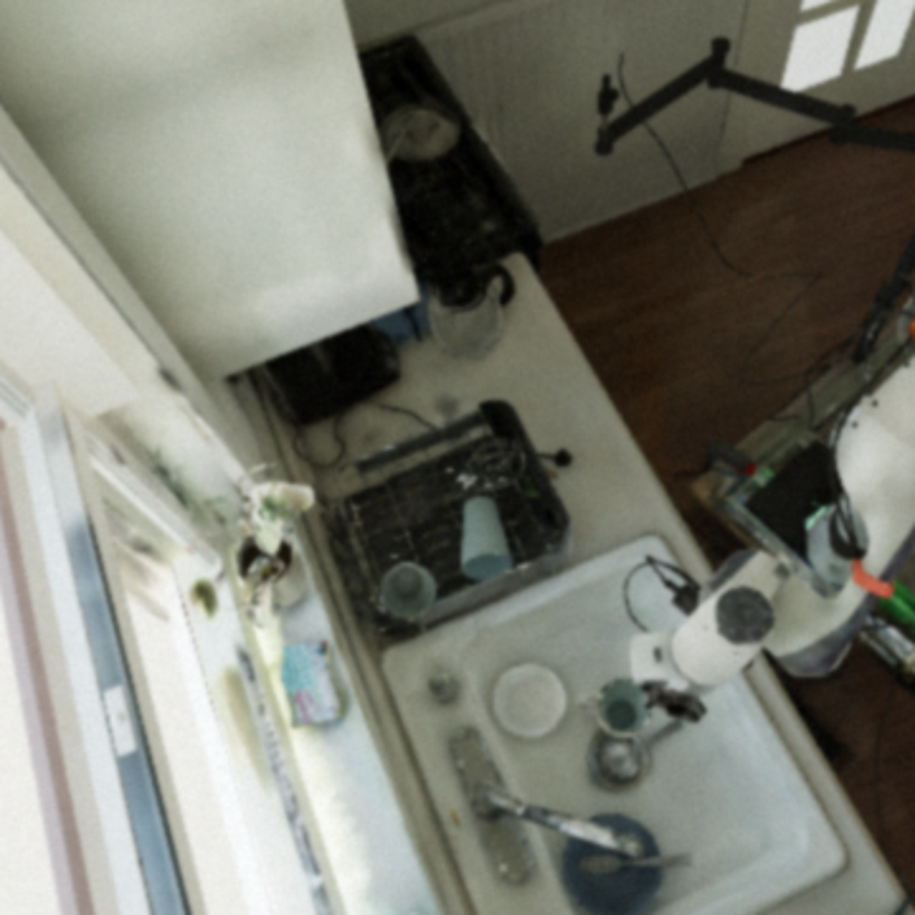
Edge to edge, how wide is the glass carafe at pixel x=470, y=297? Tell me briefly. -> Around 0.5 feet, I'd say.
What's the white dish at pixel x=531, y=693's width? Tell me briefly. -> 0.5 feet
Which lies at the greater depth: the glass carafe at pixel x=470, y=297 or the light blue cup at pixel x=485, y=543? Answer in a sentence. -> The glass carafe sits farther back.
